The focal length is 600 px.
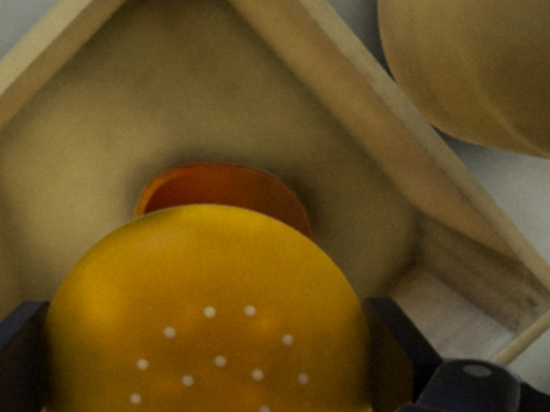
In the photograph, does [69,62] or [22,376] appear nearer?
[22,376]

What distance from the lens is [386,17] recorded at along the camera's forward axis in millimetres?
177

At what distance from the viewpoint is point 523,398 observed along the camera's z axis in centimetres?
9.6

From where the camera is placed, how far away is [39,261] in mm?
178

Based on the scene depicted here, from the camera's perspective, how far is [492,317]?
0.531ft

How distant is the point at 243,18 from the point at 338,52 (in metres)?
0.06

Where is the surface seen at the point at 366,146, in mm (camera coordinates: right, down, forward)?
(27, -18, 183)

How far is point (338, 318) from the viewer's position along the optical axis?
0.400ft

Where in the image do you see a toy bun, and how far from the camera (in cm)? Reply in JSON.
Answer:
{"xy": [166, 386], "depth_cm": 11.4}

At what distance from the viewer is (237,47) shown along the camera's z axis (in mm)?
176

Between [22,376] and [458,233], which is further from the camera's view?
[458,233]

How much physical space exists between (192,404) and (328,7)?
8.3 centimetres

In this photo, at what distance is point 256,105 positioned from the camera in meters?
0.18

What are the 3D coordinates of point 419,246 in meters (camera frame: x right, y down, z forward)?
(0.047, 0.013, 0.201)

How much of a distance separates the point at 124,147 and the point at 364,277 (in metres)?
0.09

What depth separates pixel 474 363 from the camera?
3.75 inches

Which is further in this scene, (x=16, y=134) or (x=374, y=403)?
(x=16, y=134)

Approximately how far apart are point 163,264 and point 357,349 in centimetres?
4.4
